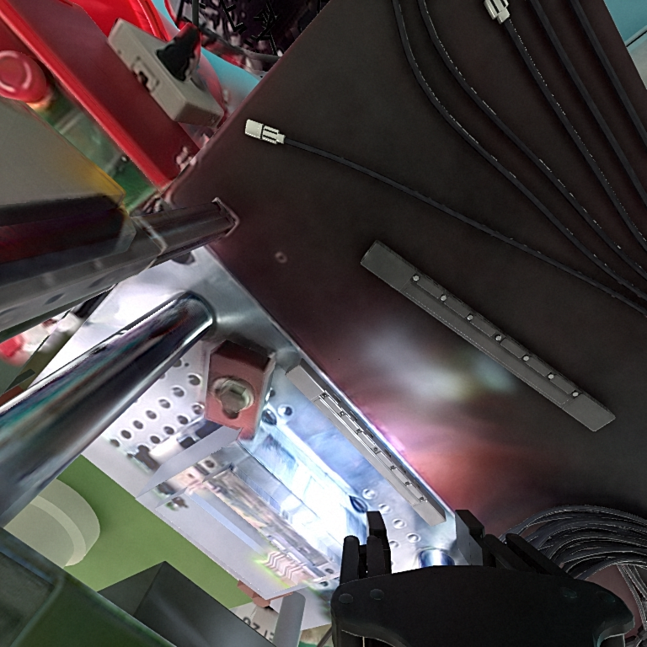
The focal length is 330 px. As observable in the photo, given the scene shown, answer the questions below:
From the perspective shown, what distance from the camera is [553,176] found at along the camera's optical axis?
191mm

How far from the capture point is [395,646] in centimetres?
9.0

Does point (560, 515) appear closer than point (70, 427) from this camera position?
No

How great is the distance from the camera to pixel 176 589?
18.3cm

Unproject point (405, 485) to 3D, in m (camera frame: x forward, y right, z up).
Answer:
(0.311, 0.077, -0.151)

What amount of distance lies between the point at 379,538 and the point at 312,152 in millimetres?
214

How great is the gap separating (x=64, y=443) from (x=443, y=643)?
166 millimetres

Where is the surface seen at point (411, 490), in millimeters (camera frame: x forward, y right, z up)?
(310, 82, -156)

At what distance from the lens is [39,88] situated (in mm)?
255

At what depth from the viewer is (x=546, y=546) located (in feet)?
0.901

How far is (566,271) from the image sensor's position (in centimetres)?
21.1

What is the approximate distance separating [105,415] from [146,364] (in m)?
0.038

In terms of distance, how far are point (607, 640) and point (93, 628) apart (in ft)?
0.515

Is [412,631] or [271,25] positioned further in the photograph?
[271,25]

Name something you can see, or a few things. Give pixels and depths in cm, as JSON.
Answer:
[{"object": "black cable", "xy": [270, 136], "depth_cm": 20.6}, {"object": "grey bar", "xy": [342, 421], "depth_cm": 29.0}]

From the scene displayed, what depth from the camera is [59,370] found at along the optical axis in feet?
0.571

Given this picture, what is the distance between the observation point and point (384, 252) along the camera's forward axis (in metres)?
0.217

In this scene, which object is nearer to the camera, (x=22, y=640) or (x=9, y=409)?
(x=22, y=640)
